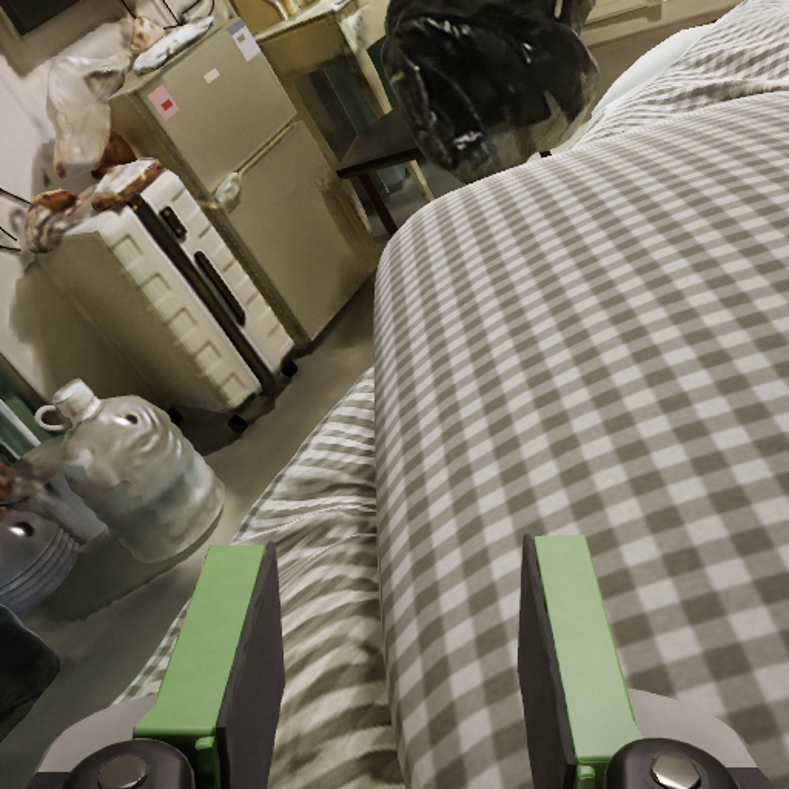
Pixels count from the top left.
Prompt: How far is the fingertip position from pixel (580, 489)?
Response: 0.19 m

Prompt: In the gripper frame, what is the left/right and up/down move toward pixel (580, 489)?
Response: right by 0.07 m, then down by 0.06 m

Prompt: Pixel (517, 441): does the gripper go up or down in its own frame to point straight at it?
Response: down

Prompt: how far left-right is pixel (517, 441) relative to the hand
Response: right by 0.05 m

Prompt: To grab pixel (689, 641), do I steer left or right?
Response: right

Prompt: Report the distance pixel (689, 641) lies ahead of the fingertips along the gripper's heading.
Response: 0.10 m

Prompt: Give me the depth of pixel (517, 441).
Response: 0.33 m

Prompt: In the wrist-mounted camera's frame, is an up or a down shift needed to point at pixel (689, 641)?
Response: down

